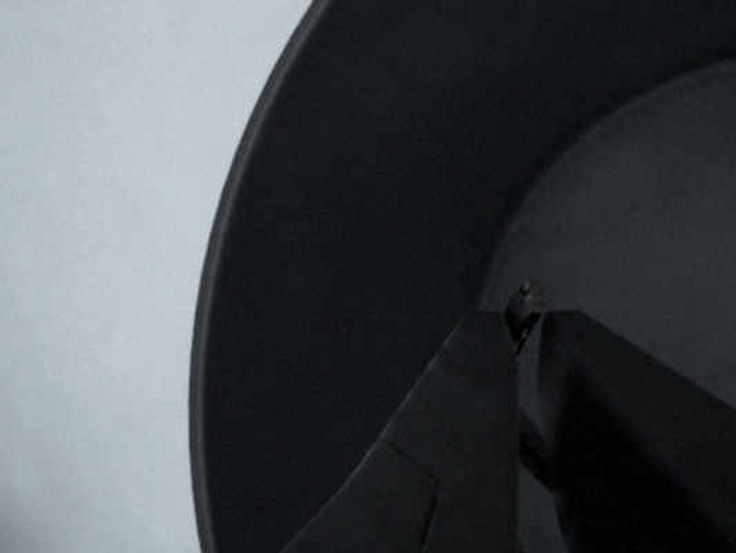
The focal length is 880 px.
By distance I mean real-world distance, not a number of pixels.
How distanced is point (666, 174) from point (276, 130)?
154mm

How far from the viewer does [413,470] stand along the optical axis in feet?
0.202

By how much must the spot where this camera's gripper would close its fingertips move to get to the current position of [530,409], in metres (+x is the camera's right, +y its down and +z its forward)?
(0.033, 0.032, 0.164)

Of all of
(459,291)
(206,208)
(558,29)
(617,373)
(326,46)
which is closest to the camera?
(617,373)

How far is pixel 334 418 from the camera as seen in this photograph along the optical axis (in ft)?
0.611

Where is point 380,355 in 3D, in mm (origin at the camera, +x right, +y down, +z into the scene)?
(3, 19, 214)

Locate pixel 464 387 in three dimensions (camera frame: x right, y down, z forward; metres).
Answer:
(0.008, 0.010, 0.076)

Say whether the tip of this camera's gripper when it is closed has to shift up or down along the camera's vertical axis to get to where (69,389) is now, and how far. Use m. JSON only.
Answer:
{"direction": "down", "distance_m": 0.033}

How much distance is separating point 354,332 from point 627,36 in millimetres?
109

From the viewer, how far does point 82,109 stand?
0.338 metres

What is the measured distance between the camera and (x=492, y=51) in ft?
0.632

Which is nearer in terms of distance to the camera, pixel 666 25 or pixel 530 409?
pixel 666 25

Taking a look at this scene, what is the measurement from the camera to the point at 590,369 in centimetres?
7.9

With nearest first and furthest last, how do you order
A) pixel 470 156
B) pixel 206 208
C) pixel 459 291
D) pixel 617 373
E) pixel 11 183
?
pixel 617 373, pixel 470 156, pixel 459 291, pixel 206 208, pixel 11 183

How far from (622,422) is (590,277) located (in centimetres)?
19.8

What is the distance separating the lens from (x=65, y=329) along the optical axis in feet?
1.089

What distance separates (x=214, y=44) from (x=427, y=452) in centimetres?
27.9

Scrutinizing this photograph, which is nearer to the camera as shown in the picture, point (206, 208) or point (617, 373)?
point (617, 373)

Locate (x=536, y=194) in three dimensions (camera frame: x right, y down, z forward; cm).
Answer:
(5.2, -2.5, 27.0)

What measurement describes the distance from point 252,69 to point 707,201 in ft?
0.528

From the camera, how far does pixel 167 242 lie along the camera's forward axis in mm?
319

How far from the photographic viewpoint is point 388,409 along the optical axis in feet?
0.716

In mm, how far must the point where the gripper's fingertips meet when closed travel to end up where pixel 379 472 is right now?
43

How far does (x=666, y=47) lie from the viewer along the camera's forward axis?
242 millimetres

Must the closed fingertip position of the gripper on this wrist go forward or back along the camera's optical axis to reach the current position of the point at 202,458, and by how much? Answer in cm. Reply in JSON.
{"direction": "forward", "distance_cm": 3.6}

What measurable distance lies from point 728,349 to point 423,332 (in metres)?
0.087

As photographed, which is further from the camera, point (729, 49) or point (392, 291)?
point (729, 49)
